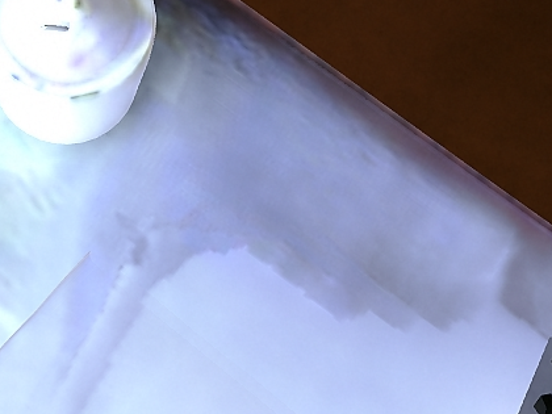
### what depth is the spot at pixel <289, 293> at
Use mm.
Approximately 587 mm.

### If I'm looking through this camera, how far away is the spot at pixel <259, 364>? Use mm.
About 580 mm.

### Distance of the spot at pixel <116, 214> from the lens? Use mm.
The spot at pixel <116, 214> sits about 588 mm away.

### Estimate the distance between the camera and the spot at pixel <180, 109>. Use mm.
Roughly 597 mm from the viewpoint.

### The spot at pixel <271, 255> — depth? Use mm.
About 589 mm from the camera.

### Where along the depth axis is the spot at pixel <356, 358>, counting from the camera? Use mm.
I'd estimate 584 mm.

